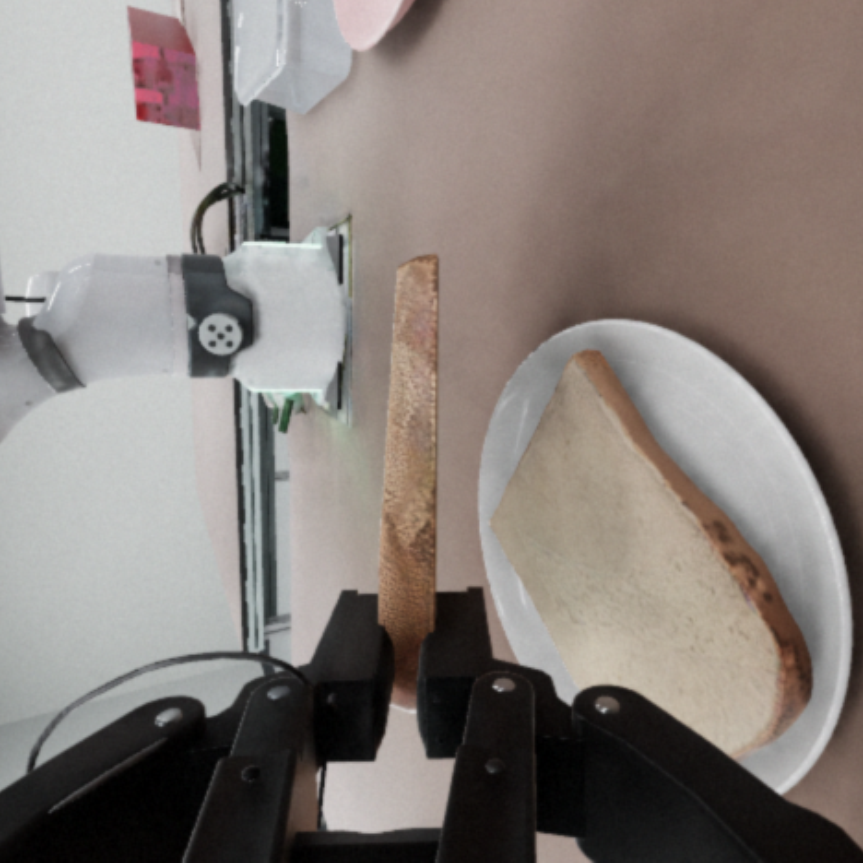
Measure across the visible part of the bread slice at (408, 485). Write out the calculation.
Physical span: about 14.3 cm
Opposite edges: (406, 711), (410, 260)
Span in pixels = sqrt((410 - 406)^2 + (711 - 260)^2) = 451 px
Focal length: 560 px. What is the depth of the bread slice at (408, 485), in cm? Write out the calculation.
Depth = focal length * physical span / span in pixels = 560 * 14.3 / 451 = 17.8 cm
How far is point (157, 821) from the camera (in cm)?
9.6
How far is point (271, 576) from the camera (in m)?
1.473
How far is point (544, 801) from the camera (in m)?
0.102
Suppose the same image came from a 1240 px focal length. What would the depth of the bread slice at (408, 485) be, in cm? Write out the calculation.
Depth = focal length * physical span / span in pixels = 1240 * 14.3 / 451 = 39.3 cm
